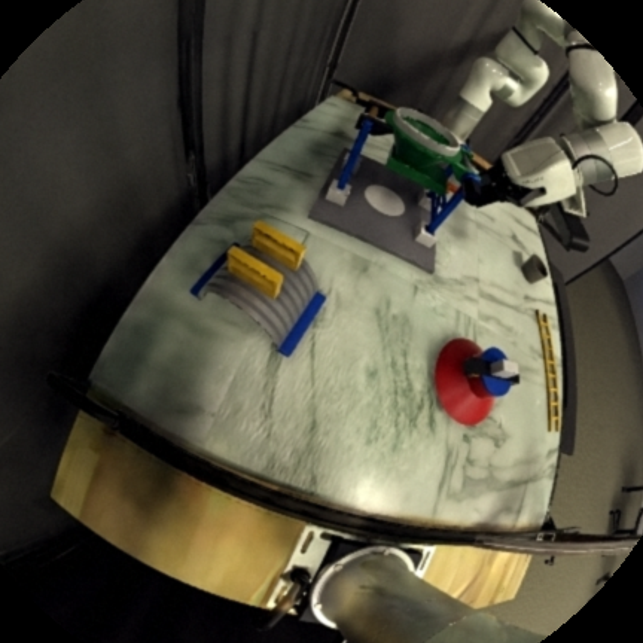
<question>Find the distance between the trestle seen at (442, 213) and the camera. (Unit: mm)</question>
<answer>353 millimeters</answer>
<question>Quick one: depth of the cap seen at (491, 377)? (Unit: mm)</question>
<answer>282 millimeters</answer>
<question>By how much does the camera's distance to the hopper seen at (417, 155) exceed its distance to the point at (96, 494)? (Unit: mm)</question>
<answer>122 millimeters</answer>
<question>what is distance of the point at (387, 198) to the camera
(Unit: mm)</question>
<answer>432 millimeters</answer>
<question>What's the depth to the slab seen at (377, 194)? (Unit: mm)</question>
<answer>429 millimeters</answer>
